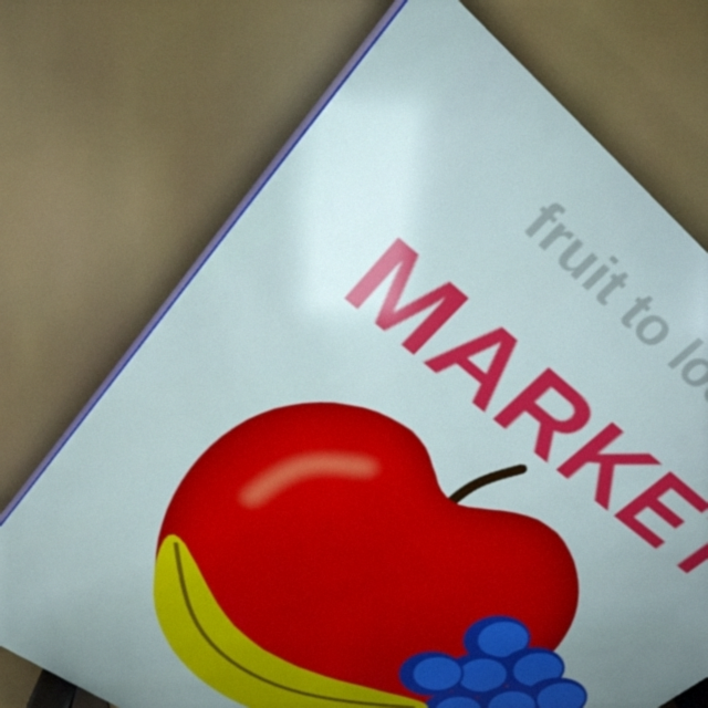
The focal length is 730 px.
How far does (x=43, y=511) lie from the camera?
9.1 centimetres

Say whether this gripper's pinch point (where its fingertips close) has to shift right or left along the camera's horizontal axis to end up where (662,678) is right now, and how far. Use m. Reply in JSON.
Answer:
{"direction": "right", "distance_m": 0.040}

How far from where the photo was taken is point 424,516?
90 mm

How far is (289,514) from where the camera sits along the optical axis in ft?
0.298

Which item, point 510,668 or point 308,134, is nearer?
point 308,134

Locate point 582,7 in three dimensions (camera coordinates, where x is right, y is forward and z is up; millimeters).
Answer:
(24, 78, 37)

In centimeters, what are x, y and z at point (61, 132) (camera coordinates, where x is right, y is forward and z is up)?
(-3.4, 8.4, 2.6)

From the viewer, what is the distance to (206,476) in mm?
88

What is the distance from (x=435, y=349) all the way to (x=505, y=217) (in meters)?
0.016

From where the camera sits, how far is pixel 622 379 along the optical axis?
8.1cm

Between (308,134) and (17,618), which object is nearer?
(308,134)

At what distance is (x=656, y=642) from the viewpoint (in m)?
0.099

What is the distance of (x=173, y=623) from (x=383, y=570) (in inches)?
1.19

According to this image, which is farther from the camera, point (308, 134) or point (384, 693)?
point (384, 693)

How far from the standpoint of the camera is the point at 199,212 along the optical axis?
8.9 cm

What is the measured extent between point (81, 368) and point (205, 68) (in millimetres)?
43

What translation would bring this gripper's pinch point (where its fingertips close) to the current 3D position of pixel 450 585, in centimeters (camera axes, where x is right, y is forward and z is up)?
(1.0, -3.4, 1.7)

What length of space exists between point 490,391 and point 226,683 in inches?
2.33

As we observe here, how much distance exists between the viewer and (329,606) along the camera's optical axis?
0.098 meters

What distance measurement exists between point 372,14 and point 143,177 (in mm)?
32

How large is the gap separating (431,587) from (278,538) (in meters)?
0.021

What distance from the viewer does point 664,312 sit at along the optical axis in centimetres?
7.8

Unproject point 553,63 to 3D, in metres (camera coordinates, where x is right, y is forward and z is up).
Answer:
(0.022, 0.081, 0.032)

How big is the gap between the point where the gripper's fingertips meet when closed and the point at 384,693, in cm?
2.5
